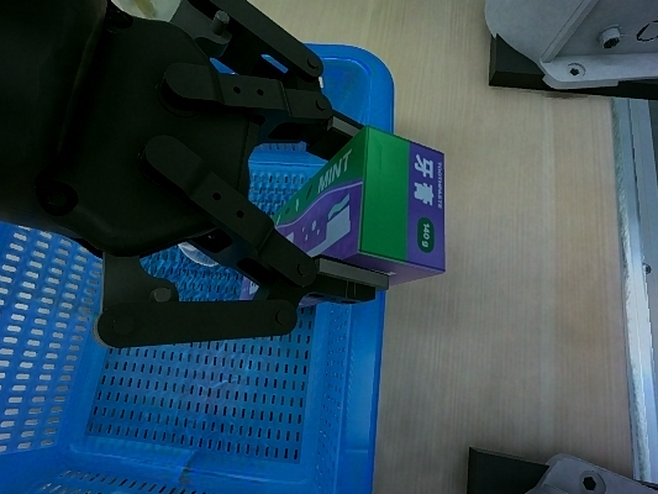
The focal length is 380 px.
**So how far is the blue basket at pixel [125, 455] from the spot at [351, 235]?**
That's roughly 0.278 metres.

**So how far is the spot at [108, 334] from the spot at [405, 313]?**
That's roughly 0.255 metres.

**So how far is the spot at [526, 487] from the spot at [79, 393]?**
That's roughly 0.341 metres.

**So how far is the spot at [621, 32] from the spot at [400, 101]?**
That's roughly 0.192 metres.

